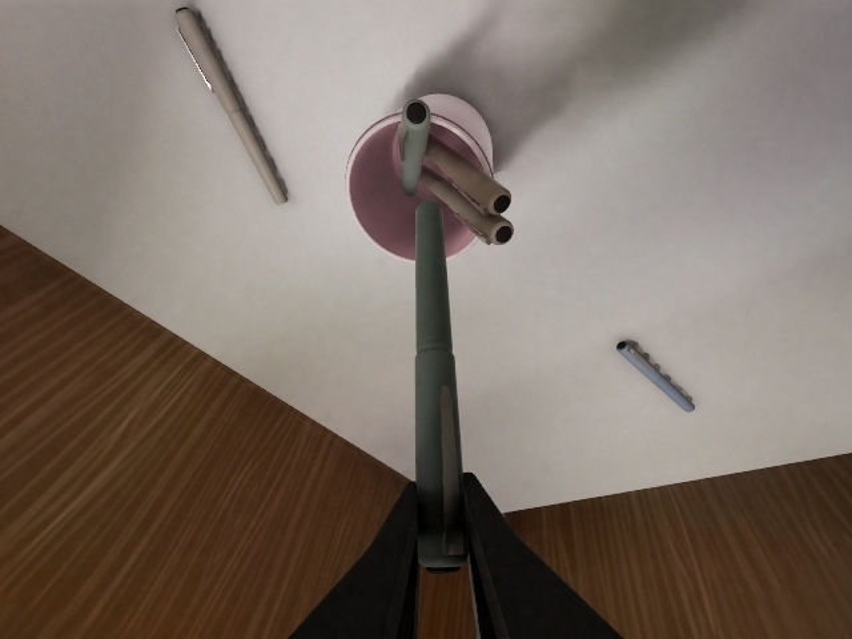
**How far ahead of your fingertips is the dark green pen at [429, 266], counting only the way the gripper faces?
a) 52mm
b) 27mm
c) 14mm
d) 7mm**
a

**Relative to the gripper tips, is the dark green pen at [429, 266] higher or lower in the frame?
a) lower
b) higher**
b

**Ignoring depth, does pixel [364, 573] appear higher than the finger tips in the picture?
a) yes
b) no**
b

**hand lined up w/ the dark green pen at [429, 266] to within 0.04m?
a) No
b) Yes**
a

